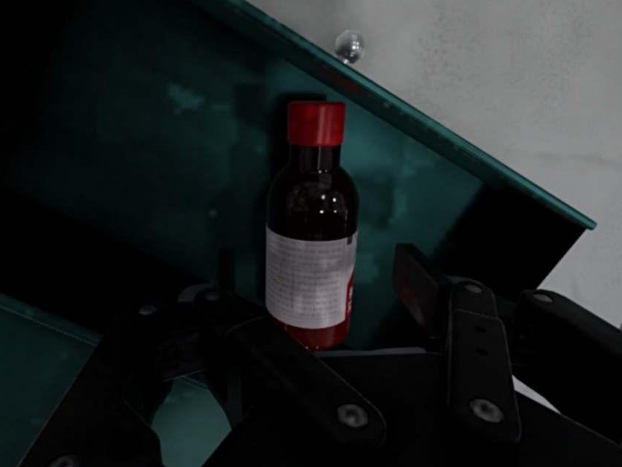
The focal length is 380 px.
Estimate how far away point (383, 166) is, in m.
0.20
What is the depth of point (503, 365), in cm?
8.3
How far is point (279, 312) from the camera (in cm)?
18.5
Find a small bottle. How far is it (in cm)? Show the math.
Location: (315, 259)
Edges: (266, 245), (355, 248)
Span in pixels = sqrt((355 - 266)**2 + (248 - 245)**2) = 89 px
Physical span ~ 4.2 cm
Depth = focal length * physical span / span in pixels = 380 * 4.2 / 89 = 17.9 cm
